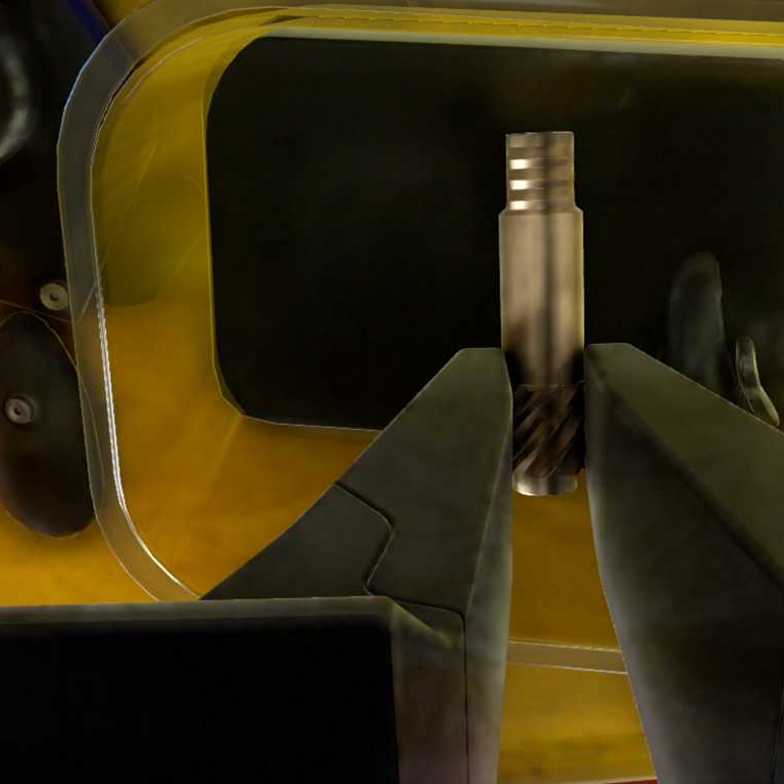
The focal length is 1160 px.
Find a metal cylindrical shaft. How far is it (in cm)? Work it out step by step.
Location: (536, 193)
Edges: (539, 132), (545, 496)
Span in pixels = sqrt((545 - 539)^2 + (496 - 132)^2) = 364 px
Physical span ≈ 3.3 cm
Distance from the camera = focal length * physical span / span in pixels = 1160 * 3.3 / 364 = 10.5 cm
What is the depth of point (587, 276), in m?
0.163
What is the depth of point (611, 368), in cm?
9.9
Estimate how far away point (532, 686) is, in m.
0.166
